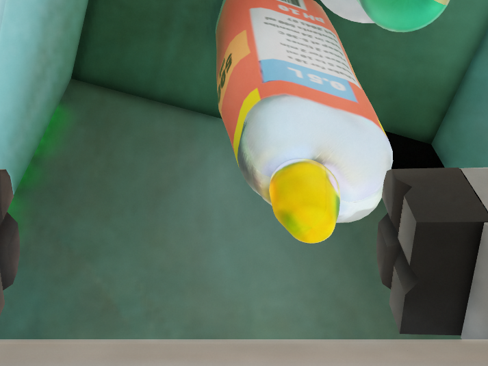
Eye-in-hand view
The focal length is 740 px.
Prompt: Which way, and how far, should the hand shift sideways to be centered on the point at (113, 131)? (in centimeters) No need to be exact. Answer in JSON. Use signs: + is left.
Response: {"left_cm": 6}

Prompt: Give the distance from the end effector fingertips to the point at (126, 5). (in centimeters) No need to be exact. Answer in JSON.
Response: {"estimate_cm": 43}

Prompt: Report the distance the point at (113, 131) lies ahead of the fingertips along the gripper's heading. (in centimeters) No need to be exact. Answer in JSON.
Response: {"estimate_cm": 35}

